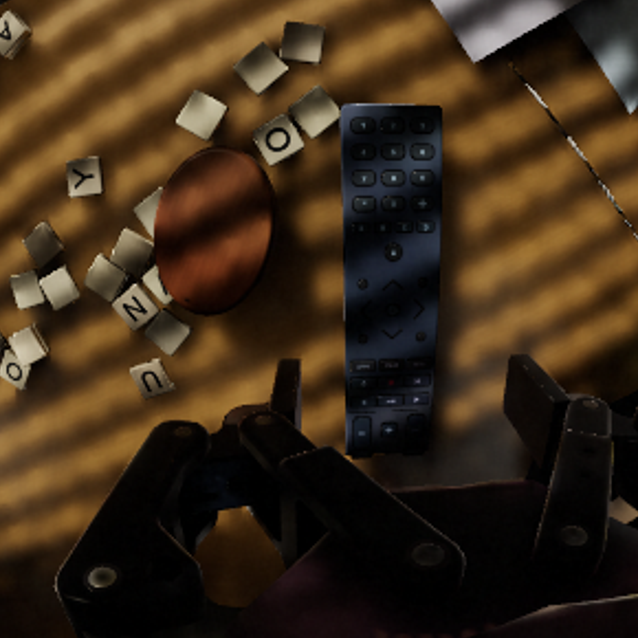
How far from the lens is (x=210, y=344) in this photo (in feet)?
0.831

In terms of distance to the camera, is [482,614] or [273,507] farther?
[273,507]

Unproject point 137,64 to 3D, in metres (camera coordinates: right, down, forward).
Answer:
(-0.086, -0.119, 0.208)

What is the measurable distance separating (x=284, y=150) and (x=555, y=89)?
0.138 m

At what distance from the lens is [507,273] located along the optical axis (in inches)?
9.61

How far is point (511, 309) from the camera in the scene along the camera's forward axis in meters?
0.250

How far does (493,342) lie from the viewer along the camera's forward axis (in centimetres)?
25.6

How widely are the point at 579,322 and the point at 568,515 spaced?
0.207 metres

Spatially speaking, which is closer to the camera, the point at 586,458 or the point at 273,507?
the point at 586,458

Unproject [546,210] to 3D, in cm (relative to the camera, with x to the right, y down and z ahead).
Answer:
(11.5, -5.3, 23.4)

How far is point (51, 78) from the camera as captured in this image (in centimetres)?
20.8

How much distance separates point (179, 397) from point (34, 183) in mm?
136

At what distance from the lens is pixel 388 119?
19.5cm

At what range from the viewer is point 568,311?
25.1 cm

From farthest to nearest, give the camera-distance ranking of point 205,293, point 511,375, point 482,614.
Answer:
point 205,293, point 511,375, point 482,614

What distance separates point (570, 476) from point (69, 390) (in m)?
0.258

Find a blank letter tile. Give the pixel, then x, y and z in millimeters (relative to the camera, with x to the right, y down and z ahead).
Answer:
(293, 45), at (-11, -122, 203)

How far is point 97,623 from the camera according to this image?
2.51 inches
